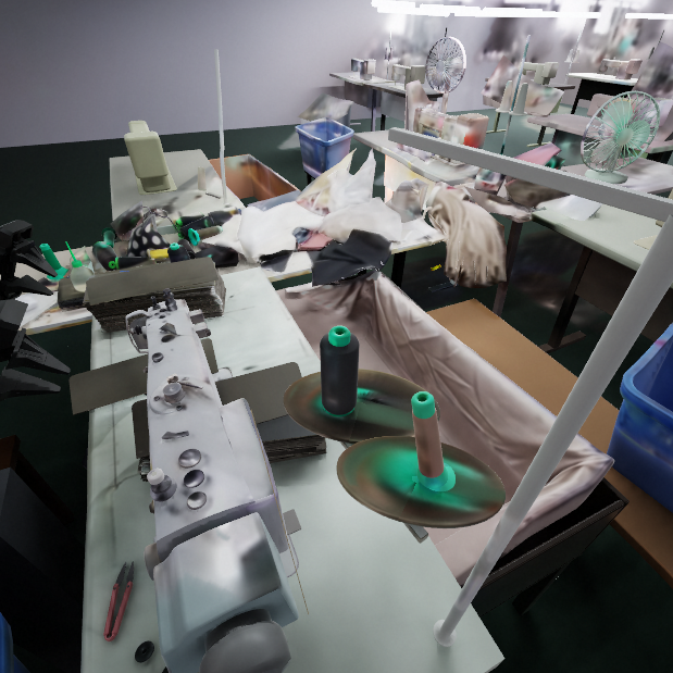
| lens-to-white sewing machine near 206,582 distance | 15.9 inches. |
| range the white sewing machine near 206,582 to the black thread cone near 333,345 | 10.9 inches. |
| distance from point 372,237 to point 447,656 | 51.6 inches. |
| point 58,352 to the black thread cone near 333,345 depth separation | 68.4 inches. |
